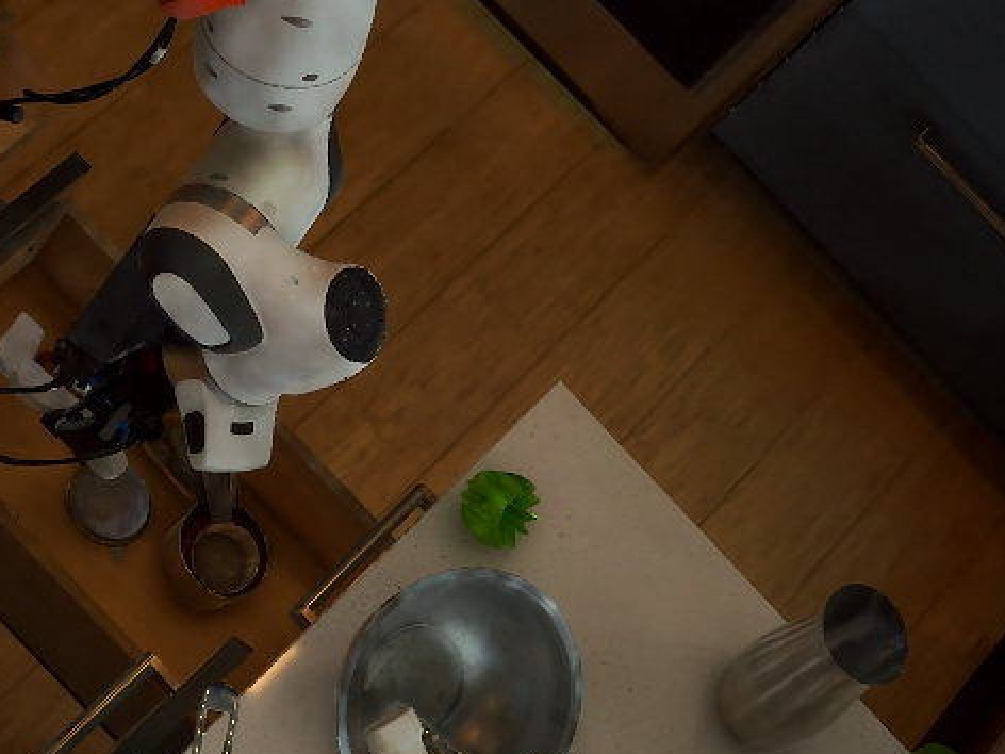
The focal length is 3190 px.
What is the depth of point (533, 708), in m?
2.350
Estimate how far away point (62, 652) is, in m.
2.584
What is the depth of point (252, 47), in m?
2.014
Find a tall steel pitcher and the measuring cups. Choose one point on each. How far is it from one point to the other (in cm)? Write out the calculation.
Tall steel pitcher: at (812, 661), depth ≈ 237.9 cm
Measuring cups: at (190, 554), depth ≈ 264.6 cm
Offset in the image plane ≈ 48.7 cm
Depth offset = 264.6 − 237.9 = 26.7 cm
Straight-line distance = √(offset in the image plane² + depth offset²) = √(48.7² + 26.7²) = 55.5 cm
